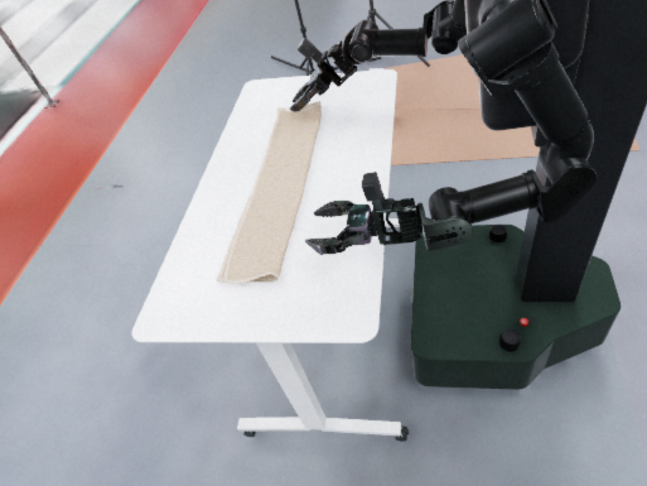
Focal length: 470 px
Measure the straight-line distance from the long beige towel located at (269,232) to the point at (410,375). No need to be exact. -> 0.9 meters
Depth of the long beige towel located at (269,232) from the viewer? No need to be exact. -> 1.3 meters
Am I right that the point at (165,433) is closer to the camera than the point at (362,215), or not? (Y/N) -> N
What distance is the point at (320,389) from the camera at? No need to be exact. -> 1.8 meters
Depth estimate for the point at (177,354), please. No need to be exact. -> 2.1 meters
Depth reading at the point at (410,375)? No need to be exact. -> 1.8 meters
What distance separates the point at (640,379) from the camera? No need to be exact. -> 1.6 meters
